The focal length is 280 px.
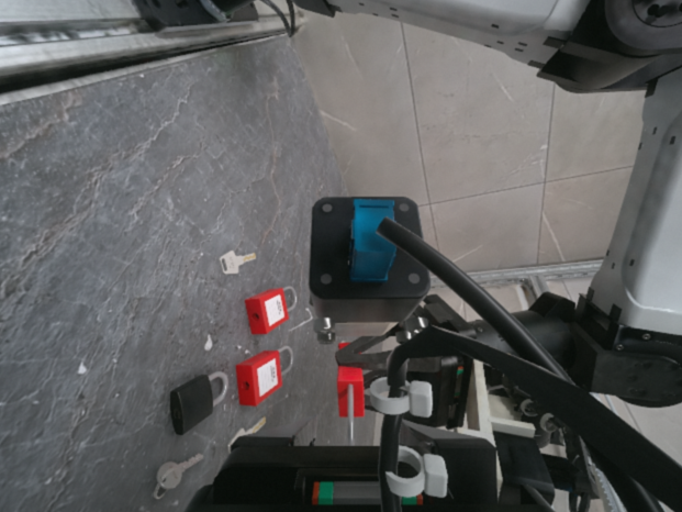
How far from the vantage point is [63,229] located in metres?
0.162

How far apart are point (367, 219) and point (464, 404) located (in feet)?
0.777

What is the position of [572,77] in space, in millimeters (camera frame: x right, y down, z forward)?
(184, -142, 225)

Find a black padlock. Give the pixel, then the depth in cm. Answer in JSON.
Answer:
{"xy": [185, 400], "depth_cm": 20.3}

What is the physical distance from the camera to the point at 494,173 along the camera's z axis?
0.660m

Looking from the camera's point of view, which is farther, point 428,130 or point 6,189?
point 428,130

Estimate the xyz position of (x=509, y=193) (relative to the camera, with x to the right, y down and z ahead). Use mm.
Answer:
(408, -151, 684)

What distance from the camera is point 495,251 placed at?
0.796 m

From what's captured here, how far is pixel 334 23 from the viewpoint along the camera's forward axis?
21.32 inches

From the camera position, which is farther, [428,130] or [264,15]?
[428,130]

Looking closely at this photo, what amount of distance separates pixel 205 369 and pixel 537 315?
0.300 m

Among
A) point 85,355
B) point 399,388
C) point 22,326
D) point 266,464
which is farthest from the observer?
point 85,355

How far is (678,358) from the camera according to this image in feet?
0.677

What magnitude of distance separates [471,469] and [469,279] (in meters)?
0.089

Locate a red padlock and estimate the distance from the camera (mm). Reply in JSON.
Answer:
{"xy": [265, 315], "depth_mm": 289}

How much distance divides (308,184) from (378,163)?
290mm

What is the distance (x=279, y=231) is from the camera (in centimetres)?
37.3

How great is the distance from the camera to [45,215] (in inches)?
6.12

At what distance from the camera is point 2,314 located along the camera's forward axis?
0.445 ft
